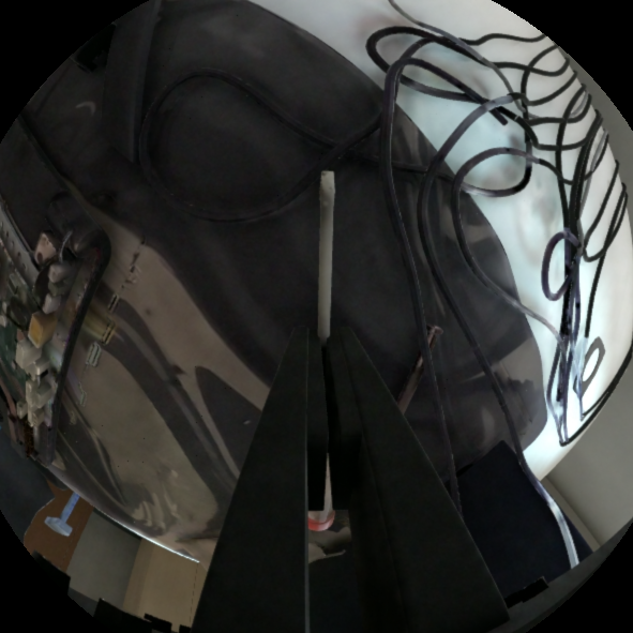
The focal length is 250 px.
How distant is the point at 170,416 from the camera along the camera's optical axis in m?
0.11

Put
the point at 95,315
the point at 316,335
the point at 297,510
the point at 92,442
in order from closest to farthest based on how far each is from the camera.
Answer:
the point at 297,510 < the point at 316,335 < the point at 95,315 < the point at 92,442

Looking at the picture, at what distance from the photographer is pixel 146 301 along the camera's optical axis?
3.51 inches

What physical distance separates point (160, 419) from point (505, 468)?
0.20 meters

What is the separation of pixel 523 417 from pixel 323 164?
21.0cm

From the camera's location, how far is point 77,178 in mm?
67

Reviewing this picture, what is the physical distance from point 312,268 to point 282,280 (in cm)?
1.2

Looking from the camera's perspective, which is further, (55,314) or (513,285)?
(513,285)

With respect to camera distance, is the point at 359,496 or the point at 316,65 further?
the point at 316,65

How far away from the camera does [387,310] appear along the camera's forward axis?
10.0 cm

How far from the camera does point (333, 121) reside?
76 mm

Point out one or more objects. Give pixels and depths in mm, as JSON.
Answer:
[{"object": "dark grey cable", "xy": [446, 443], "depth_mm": 109}]

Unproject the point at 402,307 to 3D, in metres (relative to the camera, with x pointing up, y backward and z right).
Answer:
(0.004, -0.101, 0.035)

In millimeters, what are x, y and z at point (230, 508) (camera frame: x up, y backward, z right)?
(-19, -19, -8)

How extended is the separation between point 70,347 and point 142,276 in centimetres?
5.8

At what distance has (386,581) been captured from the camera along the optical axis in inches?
0.55

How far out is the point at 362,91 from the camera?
0.235 ft

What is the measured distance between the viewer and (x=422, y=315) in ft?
0.29
